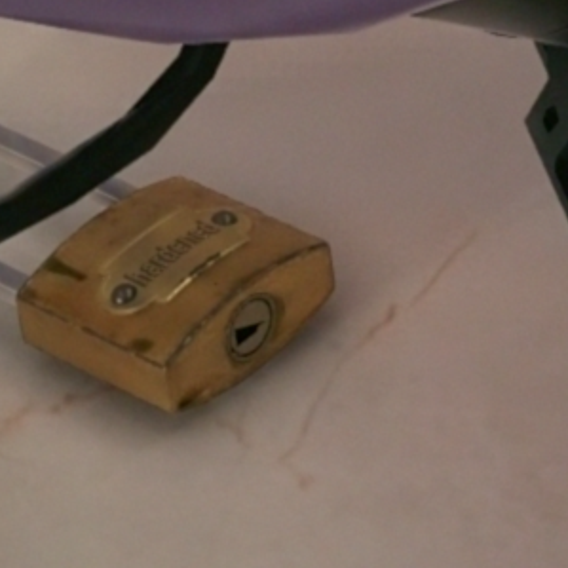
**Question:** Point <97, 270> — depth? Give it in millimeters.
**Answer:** 553

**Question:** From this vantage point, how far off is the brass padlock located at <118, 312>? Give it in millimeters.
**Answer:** 547

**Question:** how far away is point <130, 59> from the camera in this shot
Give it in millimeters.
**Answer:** 614

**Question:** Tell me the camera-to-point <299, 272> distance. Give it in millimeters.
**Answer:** 553

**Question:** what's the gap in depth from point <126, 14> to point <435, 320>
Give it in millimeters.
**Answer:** 295

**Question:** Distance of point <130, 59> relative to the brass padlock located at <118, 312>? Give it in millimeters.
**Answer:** 75

